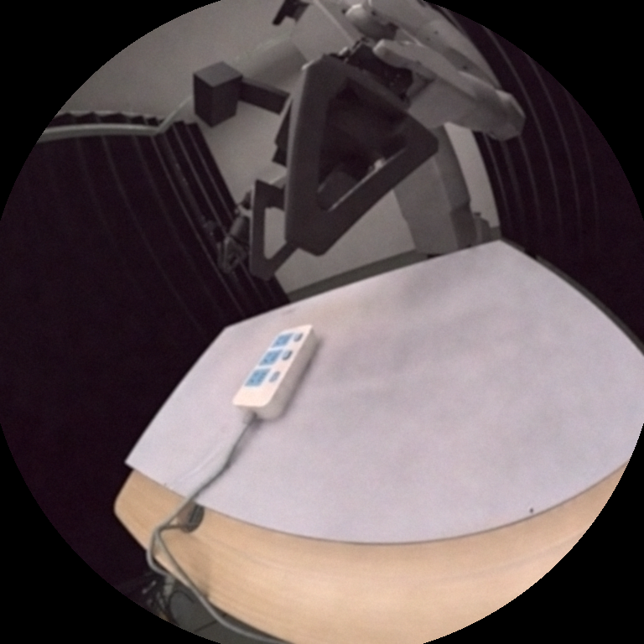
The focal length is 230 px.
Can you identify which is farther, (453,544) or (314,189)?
(453,544)

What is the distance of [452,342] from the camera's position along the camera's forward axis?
0.805 ft

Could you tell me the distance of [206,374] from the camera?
1.550 feet

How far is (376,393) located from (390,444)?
0.067 metres

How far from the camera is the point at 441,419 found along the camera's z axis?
0.574 ft

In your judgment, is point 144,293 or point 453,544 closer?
point 453,544

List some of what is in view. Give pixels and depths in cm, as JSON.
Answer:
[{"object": "white power strip", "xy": [286, 350], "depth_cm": 33.3}, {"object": "grey cable", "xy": [169, 527], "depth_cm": 15.3}]

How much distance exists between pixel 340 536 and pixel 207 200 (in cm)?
234.7

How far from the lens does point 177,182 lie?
1263 millimetres

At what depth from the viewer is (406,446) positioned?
17.0cm

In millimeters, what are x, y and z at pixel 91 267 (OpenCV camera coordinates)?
(-1249, -298, 793)

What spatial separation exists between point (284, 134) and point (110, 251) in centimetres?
144.3

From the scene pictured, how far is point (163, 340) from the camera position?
45.19 inches

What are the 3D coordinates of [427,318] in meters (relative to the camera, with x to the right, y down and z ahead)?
(0.149, -0.005, 0.307)

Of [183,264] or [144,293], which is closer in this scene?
[144,293]

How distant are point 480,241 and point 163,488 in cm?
110.8

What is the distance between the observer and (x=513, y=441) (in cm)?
12.0

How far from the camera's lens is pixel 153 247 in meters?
1.233
